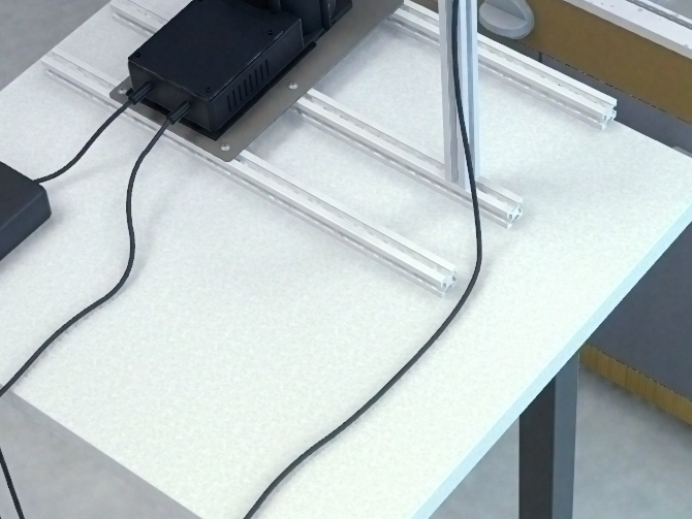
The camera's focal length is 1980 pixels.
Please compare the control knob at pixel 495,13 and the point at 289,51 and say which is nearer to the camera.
the point at 289,51
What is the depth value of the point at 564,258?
1.51 m
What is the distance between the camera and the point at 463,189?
1.54 m
